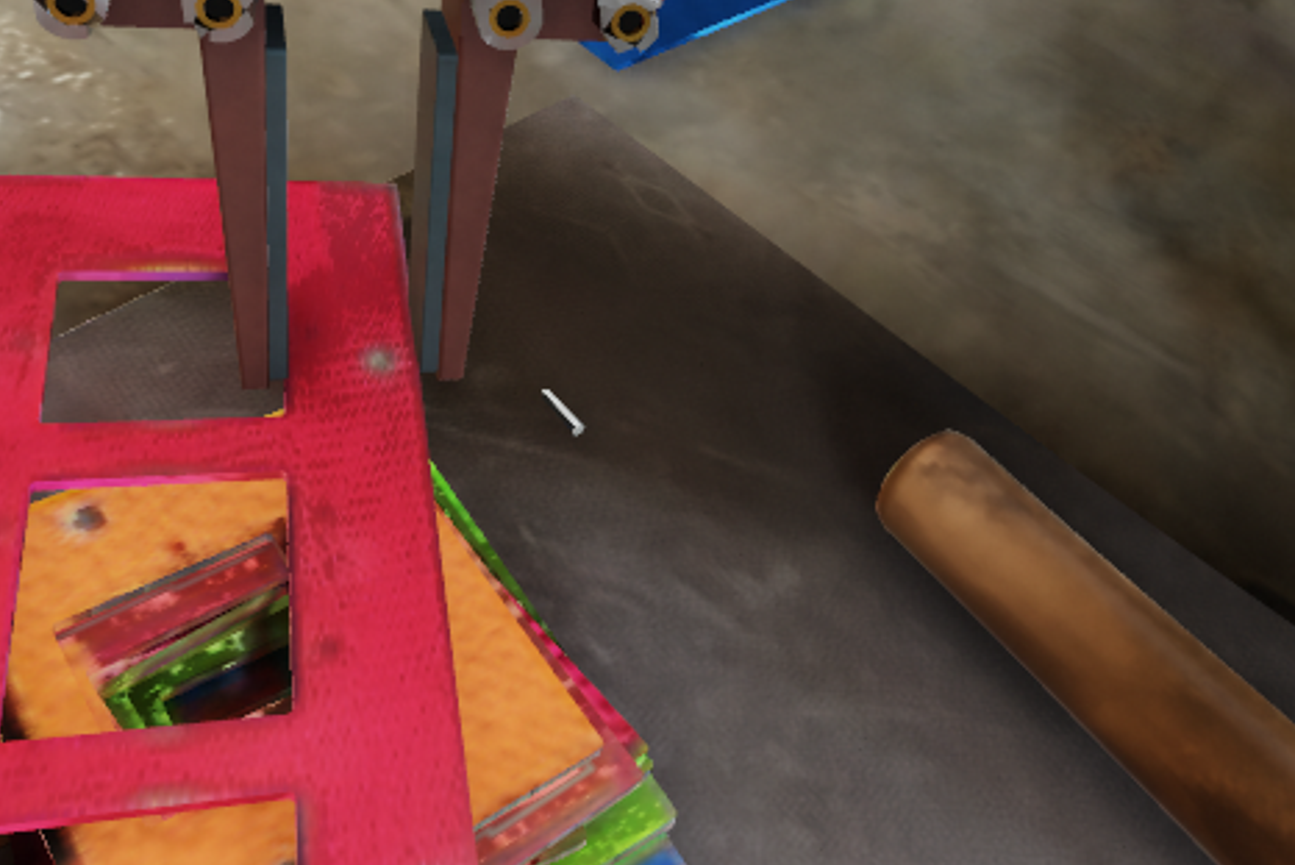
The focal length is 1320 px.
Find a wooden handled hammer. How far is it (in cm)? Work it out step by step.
Position in the image: (1132, 707)
Edge pixels: (1139, 784), (1236, 674)
Span in pixels = √((1236 - 1139)² + (784 - 674)²) = 147 px
Physical span ≈ 2.8 cm
Distance = focal length × physical span / span in pixels = 1320 × 2.8 / 147 = 25.1 cm
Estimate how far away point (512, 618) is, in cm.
20.9
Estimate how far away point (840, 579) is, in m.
0.29
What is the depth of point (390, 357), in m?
0.23
